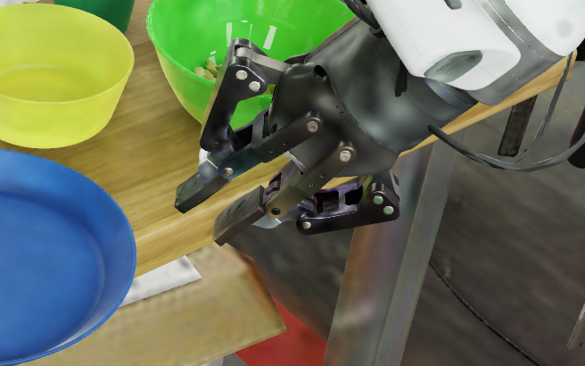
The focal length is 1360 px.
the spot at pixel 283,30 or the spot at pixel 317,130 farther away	the spot at pixel 283,30
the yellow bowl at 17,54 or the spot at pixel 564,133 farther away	the spot at pixel 564,133
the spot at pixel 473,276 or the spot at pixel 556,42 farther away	the spot at pixel 473,276
